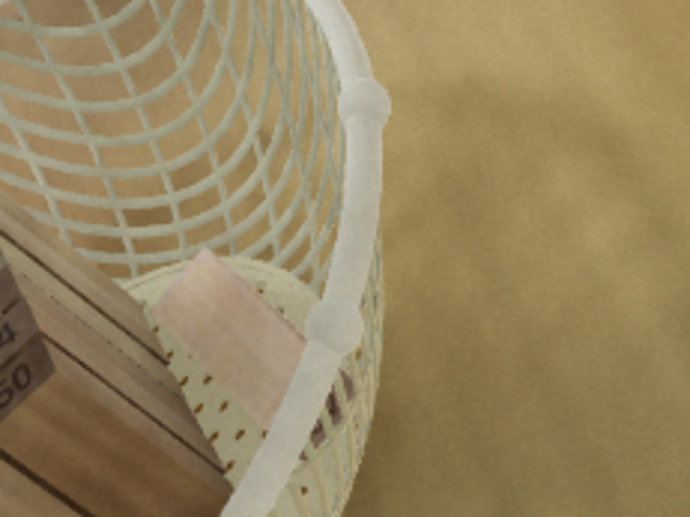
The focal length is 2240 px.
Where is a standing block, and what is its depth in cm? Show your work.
Location: (31, 395)
Opposite edges: (69, 496), (133, 409)
Size in pixels = √((133 - 69)² + (496 - 409)²) = 108 px
Actual size ≈ 2.4 cm
Depth = focal length × actual size / size in pixels = 2240 × 2.4 / 108 = 49.8 cm
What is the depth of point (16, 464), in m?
0.49
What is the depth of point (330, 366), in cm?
41.3
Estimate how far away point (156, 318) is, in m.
0.55
